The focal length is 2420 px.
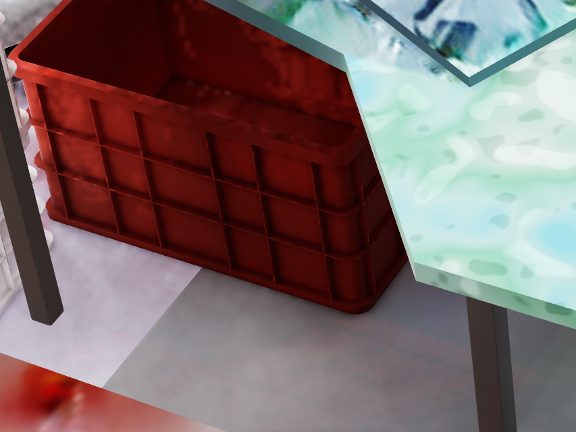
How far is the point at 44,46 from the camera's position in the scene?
3.872m

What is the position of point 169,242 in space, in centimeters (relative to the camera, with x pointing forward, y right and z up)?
(390.1, -19.1, -4.3)

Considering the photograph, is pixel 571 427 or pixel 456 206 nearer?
pixel 456 206

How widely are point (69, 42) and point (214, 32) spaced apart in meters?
0.299

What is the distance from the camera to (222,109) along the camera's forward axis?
13.655 feet

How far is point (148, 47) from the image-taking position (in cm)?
414.8

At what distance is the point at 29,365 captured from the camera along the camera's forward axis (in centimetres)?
375.5

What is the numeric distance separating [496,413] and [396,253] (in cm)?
62.7

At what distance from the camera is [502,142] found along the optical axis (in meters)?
2.723

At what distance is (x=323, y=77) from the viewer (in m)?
4.049

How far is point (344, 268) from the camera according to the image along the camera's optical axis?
3.711 m

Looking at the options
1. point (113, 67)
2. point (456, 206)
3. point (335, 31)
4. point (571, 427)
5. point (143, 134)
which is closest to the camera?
point (456, 206)

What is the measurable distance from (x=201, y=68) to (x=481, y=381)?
3.845 ft

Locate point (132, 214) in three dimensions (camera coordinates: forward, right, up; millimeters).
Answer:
(3905, -251, 2)

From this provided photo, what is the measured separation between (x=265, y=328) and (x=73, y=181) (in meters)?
0.427

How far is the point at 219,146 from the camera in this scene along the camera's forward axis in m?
3.678

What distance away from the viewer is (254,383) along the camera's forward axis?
3.666 m

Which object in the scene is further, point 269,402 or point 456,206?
point 269,402

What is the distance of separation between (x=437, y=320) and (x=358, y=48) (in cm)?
92.1

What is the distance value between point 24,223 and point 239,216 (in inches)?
13.28

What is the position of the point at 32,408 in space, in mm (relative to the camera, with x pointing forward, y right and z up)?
(3683, -389, -293)

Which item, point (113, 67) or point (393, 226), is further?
point (113, 67)

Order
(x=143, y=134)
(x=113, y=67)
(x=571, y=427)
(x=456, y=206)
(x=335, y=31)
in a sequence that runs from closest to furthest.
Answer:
(x=456, y=206) → (x=335, y=31) → (x=571, y=427) → (x=143, y=134) → (x=113, y=67)
